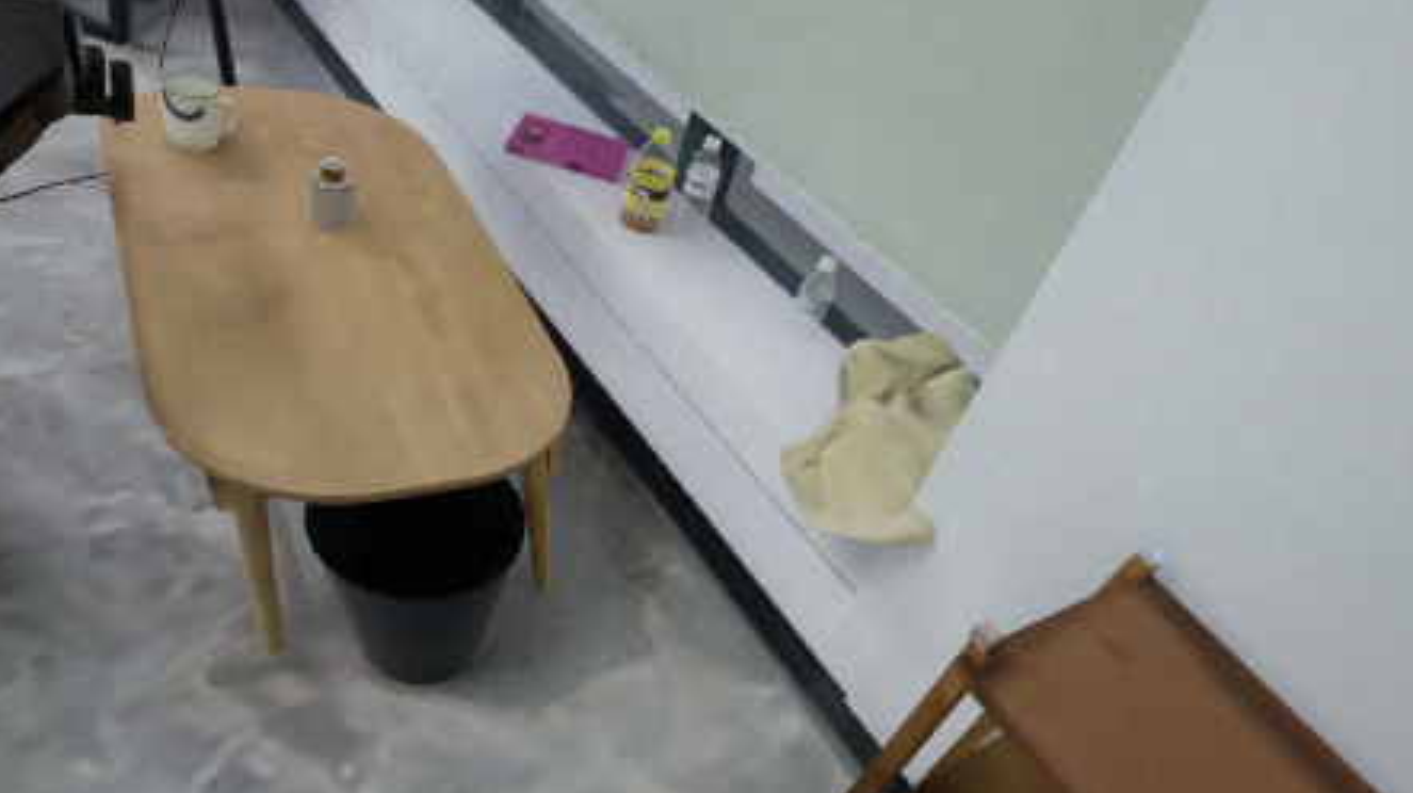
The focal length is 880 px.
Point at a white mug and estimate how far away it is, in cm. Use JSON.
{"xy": [196, 119], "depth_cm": 138.9}
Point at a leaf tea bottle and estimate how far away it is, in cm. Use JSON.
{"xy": [650, 203], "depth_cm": 171.1}
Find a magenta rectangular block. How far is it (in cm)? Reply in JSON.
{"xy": [541, 132], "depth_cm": 191.8}
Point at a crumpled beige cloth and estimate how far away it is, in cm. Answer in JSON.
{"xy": [903, 378], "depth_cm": 134.4}
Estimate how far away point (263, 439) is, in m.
1.015
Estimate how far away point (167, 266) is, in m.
1.192
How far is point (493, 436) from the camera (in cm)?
112.6
